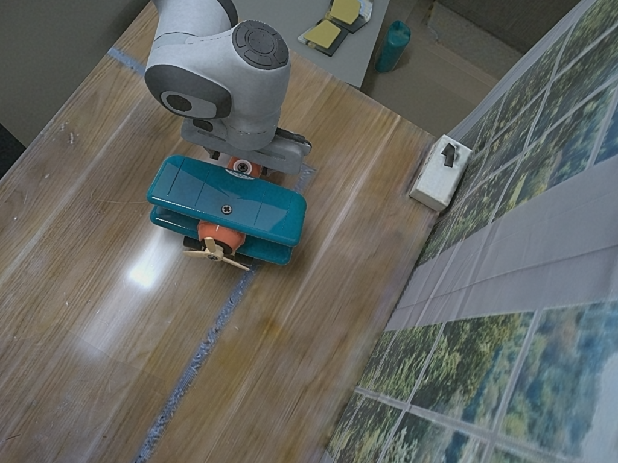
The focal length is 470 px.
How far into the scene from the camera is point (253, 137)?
2.165ft

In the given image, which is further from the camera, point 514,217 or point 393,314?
point 393,314

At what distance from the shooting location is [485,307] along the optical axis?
51.2 cm

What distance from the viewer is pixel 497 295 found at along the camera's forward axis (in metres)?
0.499

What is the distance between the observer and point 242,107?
59.7 cm

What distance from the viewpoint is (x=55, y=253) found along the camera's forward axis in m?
0.822

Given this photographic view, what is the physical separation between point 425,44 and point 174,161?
1.710m

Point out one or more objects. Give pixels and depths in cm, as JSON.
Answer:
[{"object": "teal cylinder", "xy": [384, 55], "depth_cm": 191.4}, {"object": "small white box", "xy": [451, 155], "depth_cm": 93.5}]

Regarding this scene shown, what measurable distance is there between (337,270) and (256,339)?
200 mm

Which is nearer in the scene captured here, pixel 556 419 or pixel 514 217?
pixel 556 419

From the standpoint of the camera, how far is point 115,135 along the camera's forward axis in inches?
34.98

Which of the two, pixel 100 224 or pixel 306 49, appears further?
pixel 306 49

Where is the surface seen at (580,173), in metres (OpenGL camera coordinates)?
(0.271, 0.058, -0.466)

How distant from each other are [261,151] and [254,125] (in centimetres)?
10.1

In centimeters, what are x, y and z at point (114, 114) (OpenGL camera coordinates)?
(-37.4, 22.5, -89.8)

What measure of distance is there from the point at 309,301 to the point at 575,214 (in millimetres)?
525

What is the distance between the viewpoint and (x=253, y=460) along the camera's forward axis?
795 millimetres

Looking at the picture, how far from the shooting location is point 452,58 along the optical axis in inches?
83.09
